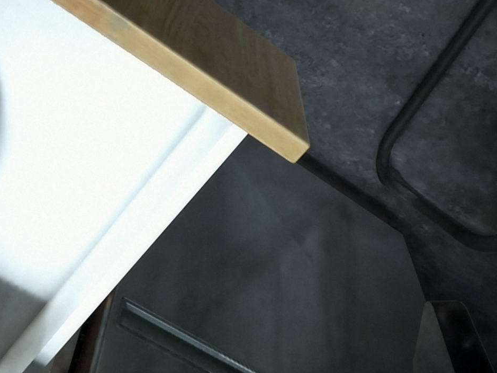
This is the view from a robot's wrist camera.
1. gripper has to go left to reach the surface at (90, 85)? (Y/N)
Y.
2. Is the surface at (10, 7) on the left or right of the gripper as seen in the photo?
For the surface at (10, 7), it's left.
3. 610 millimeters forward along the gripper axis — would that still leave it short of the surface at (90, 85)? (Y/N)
N.
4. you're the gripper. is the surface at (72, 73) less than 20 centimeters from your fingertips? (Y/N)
N.
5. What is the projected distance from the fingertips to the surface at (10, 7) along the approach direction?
I'd say 0.402 meters.
